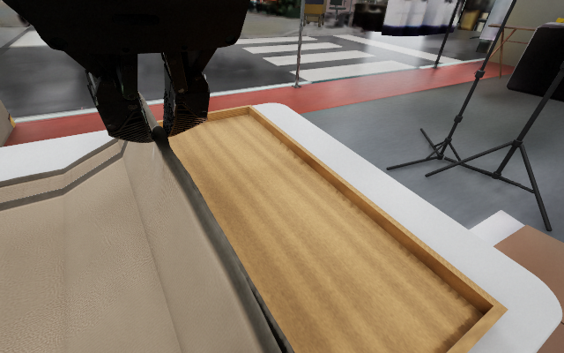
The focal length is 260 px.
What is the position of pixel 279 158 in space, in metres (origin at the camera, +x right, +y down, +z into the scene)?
(-0.004, -0.030, 0.432)

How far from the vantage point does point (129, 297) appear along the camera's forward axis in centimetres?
21.2

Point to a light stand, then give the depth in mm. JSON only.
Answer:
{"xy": [544, 214], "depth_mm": 1428}

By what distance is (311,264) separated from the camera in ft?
0.891

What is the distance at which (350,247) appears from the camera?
0.291 metres

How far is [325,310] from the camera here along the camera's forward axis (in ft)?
0.767

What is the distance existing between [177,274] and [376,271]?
0.630 feet

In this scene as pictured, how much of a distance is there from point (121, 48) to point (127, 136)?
9.8 cm

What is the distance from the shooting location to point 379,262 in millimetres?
277

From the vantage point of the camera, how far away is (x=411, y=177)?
1.791 metres

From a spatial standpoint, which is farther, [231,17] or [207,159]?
[207,159]

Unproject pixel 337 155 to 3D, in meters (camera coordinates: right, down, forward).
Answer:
(0.098, -0.037, 0.463)

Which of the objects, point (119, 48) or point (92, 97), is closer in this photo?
point (119, 48)

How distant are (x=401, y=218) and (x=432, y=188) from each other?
5.213ft

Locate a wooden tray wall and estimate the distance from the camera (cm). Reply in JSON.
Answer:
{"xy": [468, 291], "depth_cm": 24.3}

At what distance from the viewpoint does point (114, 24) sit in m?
0.101

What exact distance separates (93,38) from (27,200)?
346mm

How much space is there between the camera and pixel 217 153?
0.436 meters

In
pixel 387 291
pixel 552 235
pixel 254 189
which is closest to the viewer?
pixel 387 291
